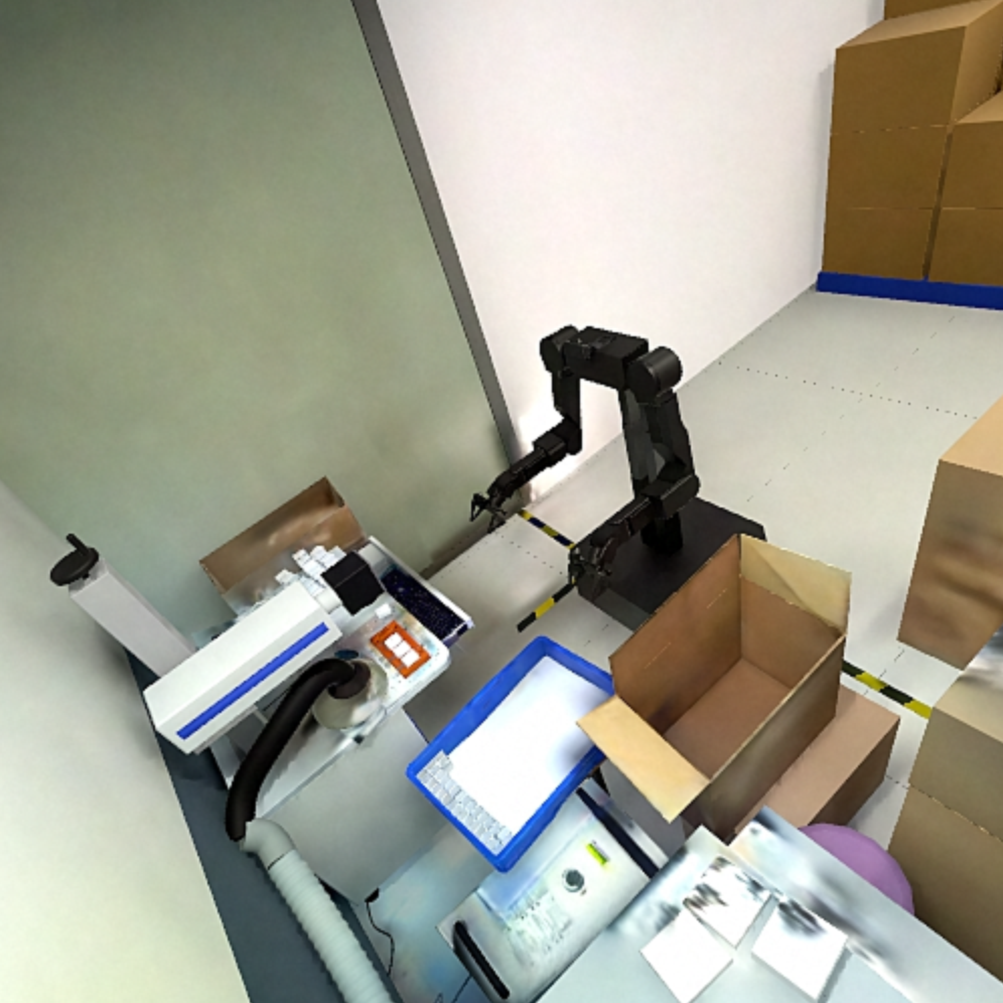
Can I get the width of the large carton at pixel x=742, y=645 (m)? 0.69 m
